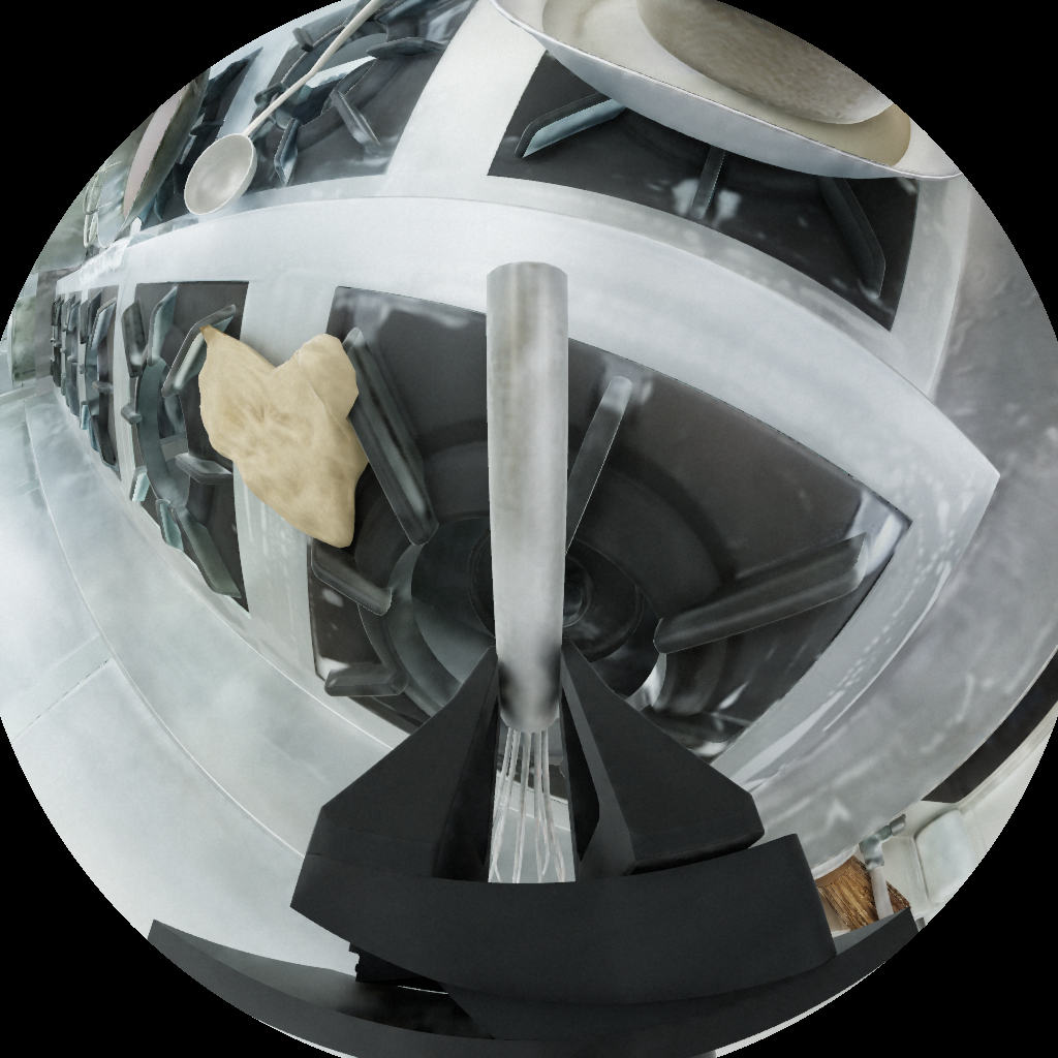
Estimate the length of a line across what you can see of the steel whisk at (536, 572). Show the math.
Real span ≈ 1.7 cm
Endpoints: (492, 572), (563, 572)
Span in pixels = 563 - 492 = 71 px
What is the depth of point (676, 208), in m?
0.174
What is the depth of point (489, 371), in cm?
7.9
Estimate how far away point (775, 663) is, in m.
0.163
